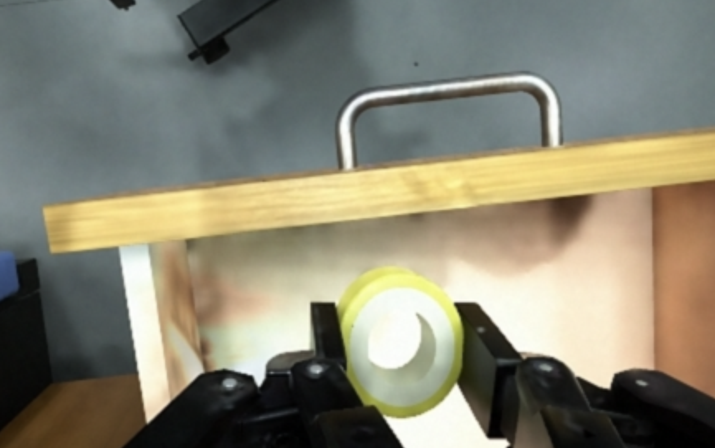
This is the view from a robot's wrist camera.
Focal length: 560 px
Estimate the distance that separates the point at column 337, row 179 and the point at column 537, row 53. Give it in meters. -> 0.951 metres
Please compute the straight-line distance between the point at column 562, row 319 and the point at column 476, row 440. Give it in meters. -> 0.088 metres
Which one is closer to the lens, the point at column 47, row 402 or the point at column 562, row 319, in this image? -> The point at column 562, row 319
